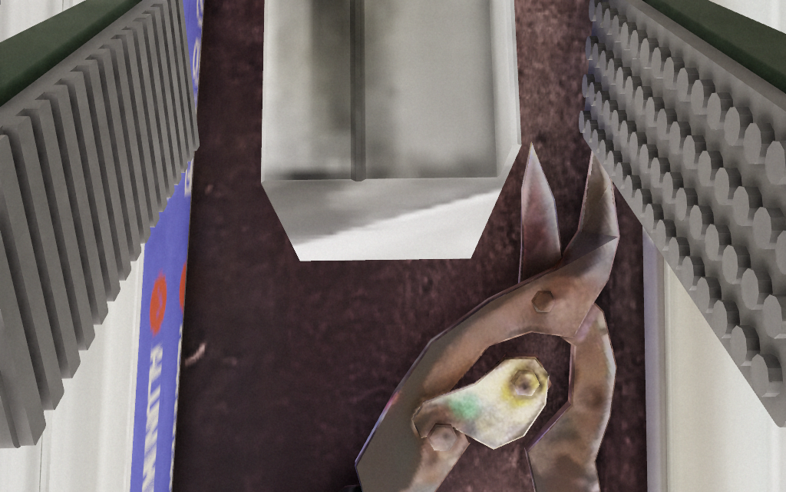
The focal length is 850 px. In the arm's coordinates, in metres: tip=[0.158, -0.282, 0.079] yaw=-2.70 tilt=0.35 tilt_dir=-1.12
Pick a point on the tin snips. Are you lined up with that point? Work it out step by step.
Tin snips: at (558, 452)
Spot straight below the gripper: (386, 84)
Gap right in the picture: about 0.055 m
Gap up in the picture: about -0.115 m
Picture right, in the arm's axes = (cos(yaw), sin(yaw)) = (cos(-2.70), sin(-2.70)) = (-0.904, -0.427)
Picture up, in the arm's axes = (-sin(yaw), cos(yaw)) = (0.427, -0.904)
Move = gap right * picture right + gap up * picture up = 0.055 * (-0.904, -0.427) + (-0.115) * (0.427, -0.904) = (-0.099, 0.080) m
New position = tip + move = (0.158, -0.282) + (-0.099, 0.080) = (0.059, -0.202) m
Length of the move = sqrt((-0.099)^2 + 0.080^2) = 0.127 m
Lined up (within 0.02 m)? 0.127 >= 0.02, so no
